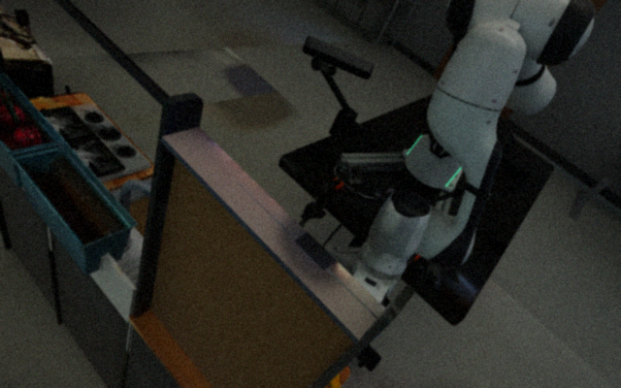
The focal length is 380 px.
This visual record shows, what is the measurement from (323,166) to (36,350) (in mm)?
1032

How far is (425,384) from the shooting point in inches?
61.12

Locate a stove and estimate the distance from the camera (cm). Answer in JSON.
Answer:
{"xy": [135, 165], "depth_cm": 102.2}

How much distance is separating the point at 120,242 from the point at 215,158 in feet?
1.280

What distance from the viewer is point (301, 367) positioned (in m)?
0.500

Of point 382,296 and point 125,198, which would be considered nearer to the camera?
point 382,296

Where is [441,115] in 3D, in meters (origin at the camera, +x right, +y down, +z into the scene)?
(0.210, -0.125, 0.605)

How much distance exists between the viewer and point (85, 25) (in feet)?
1.706

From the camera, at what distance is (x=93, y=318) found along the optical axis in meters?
0.957

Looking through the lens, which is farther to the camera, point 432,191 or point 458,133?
point 432,191

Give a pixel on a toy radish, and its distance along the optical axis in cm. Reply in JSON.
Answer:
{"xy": [32, 136], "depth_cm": 77.7}

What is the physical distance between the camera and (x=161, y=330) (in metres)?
0.764

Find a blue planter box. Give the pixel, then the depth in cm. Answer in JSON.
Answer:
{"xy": [86, 265], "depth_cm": 70.8}

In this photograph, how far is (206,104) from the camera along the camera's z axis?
2.354m

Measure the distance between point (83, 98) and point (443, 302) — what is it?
3.826 feet

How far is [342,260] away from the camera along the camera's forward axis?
0.750 m

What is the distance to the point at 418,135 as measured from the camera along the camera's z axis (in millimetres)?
1409

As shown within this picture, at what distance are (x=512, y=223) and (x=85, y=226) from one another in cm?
118.7

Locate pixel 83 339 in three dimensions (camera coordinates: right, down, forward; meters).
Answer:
(-0.663, 0.424, 1.107)

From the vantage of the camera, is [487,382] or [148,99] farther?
[148,99]
